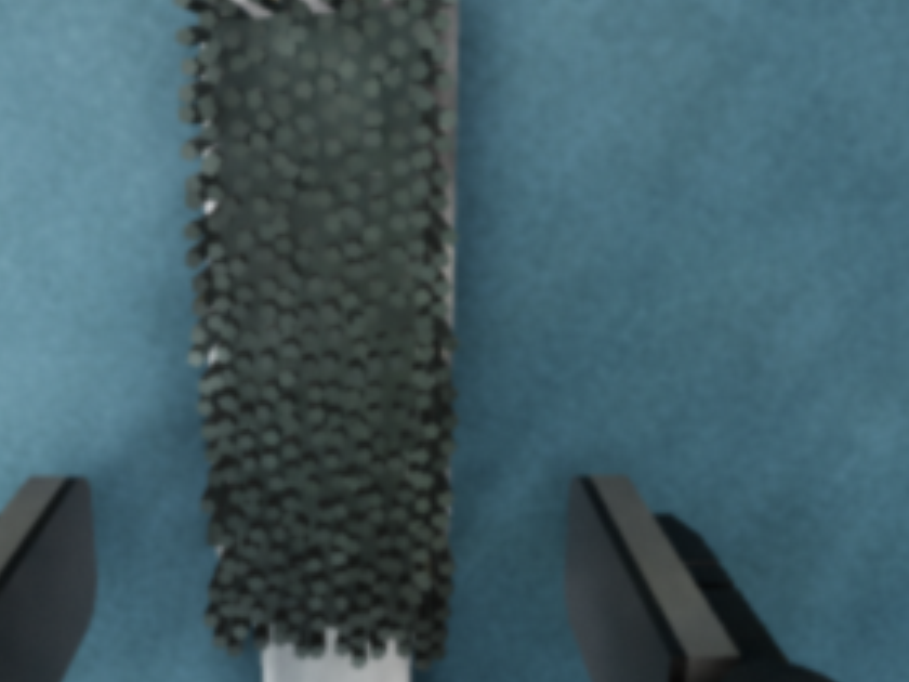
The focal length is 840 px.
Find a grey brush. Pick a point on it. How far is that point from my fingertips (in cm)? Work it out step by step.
Where the fingertips would meet: pixel (330, 537), depth: about 11.6 cm
Grey brush: pixel (329, 485), depth: about 10.6 cm
Ahead = object depth - fingertip depth = 10.6 - 11.6 = -1.0 cm
Right of the fingertips: about 0.0 cm
Down from the fingertips: about -1.0 cm
Straight-line distance = sqrt(ahead^2 + right^2 + down^2) = sqrt((-1.0)^2 + 0.0^2 + (-1.0)^2) = 1.4 cm
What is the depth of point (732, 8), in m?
0.123
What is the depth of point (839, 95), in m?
0.125
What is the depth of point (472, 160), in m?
0.128
